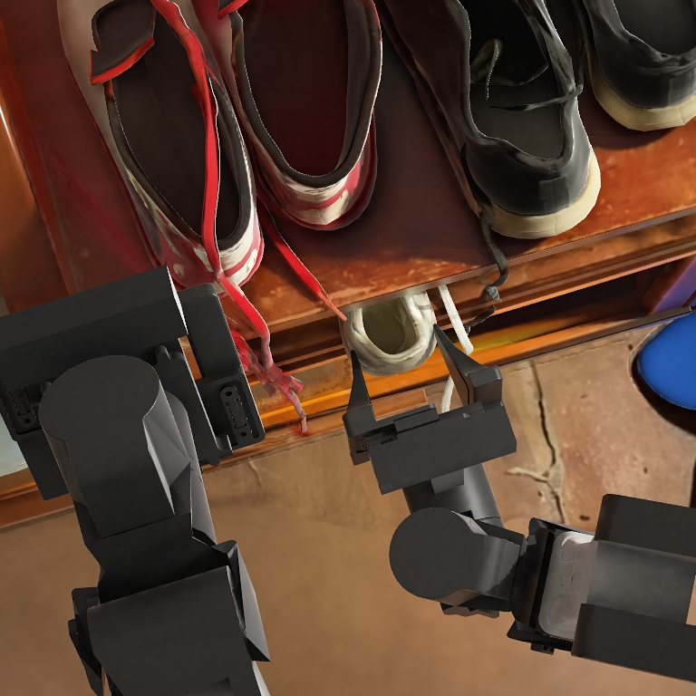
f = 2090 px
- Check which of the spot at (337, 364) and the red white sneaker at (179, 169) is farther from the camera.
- The more distant is the spot at (337, 364).
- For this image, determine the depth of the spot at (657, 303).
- Estimated at 185 cm.
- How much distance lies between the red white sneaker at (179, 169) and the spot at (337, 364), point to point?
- Approximately 38 cm.
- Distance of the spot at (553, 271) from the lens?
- Approximately 155 cm.
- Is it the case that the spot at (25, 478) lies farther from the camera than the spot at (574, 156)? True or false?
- true
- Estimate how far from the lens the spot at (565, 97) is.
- Somewhere near 132 cm.
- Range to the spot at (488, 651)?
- Around 201 cm.
